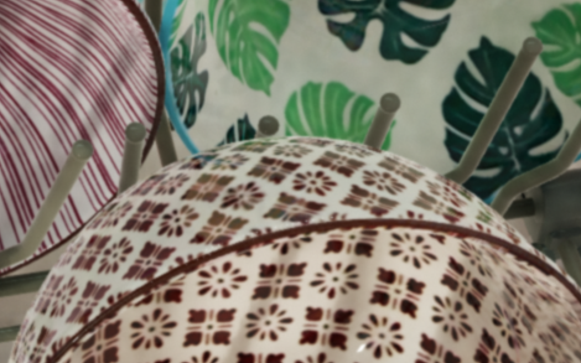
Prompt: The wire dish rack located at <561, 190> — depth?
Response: around 0.468m

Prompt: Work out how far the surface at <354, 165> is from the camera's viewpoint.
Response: around 0.342m

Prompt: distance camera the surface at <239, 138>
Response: around 0.444m

